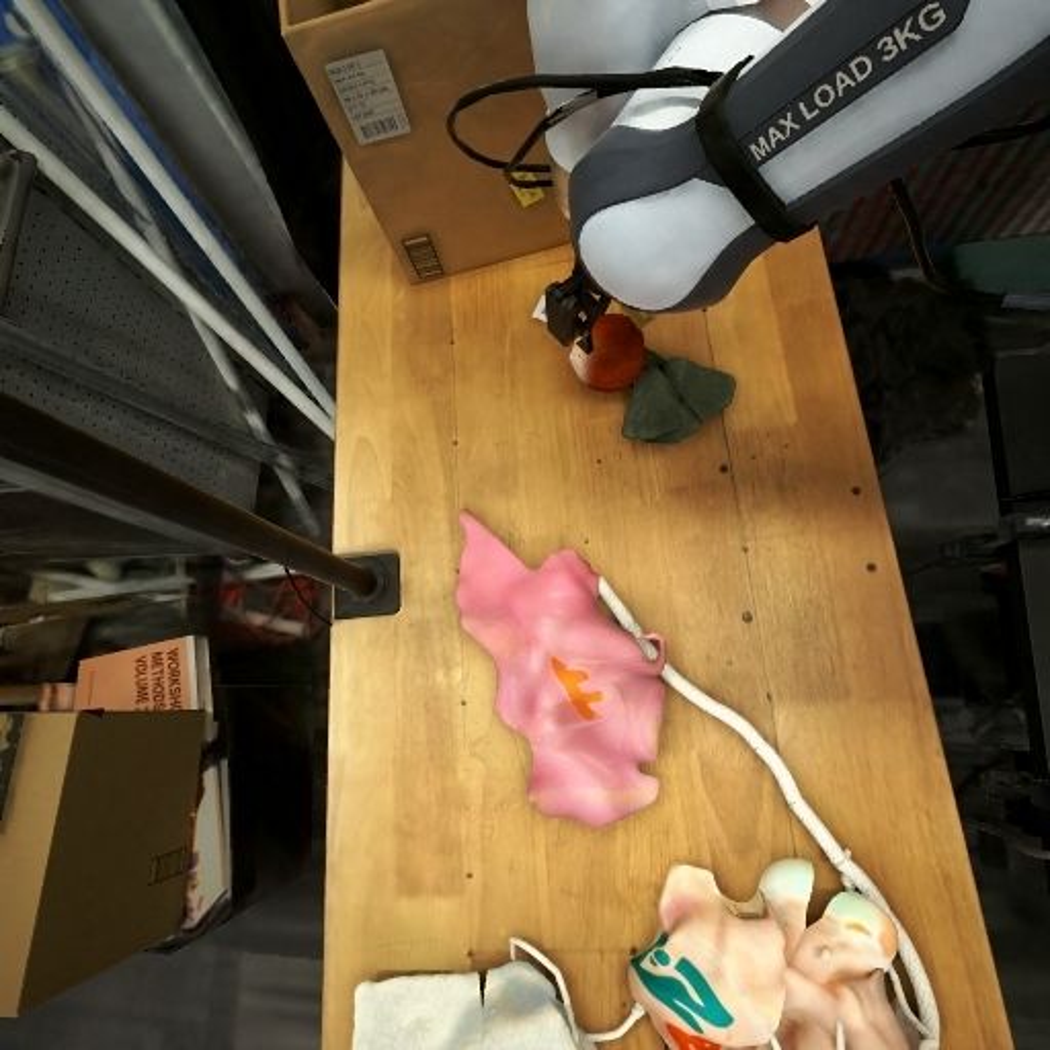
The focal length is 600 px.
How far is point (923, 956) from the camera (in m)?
0.51
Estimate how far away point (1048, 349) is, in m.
1.48
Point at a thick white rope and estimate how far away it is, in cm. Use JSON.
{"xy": [866, 886], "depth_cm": 51.6}
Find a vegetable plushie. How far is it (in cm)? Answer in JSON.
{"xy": [616, 355], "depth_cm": 62.9}
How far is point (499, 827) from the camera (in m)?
0.59
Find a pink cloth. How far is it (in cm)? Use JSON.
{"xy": [577, 727], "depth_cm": 56.1}
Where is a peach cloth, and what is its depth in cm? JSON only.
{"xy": [727, 981], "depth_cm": 48.4}
